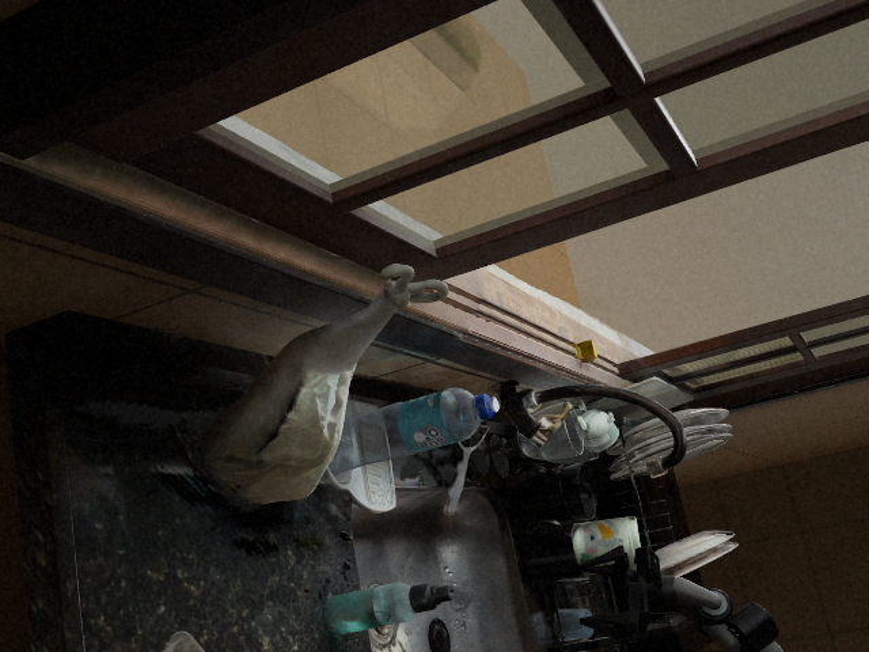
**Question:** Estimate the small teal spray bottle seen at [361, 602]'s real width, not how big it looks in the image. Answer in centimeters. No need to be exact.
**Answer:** 4 cm.

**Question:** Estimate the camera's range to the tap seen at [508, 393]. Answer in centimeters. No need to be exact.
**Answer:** 153 cm.

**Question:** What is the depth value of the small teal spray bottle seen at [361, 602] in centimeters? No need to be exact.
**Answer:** 115 cm.

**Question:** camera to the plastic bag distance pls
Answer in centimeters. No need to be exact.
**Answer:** 98 cm.

